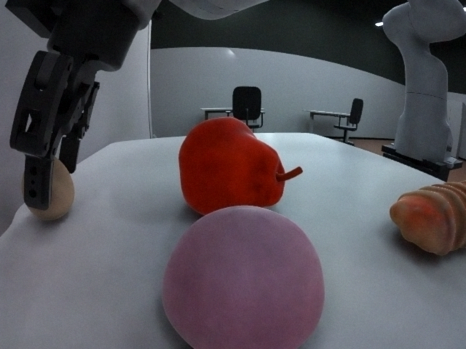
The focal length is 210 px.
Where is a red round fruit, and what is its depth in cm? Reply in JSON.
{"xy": [207, 151], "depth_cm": 13.5}
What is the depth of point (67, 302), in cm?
6.9
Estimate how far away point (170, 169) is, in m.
0.277
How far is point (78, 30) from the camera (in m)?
0.091
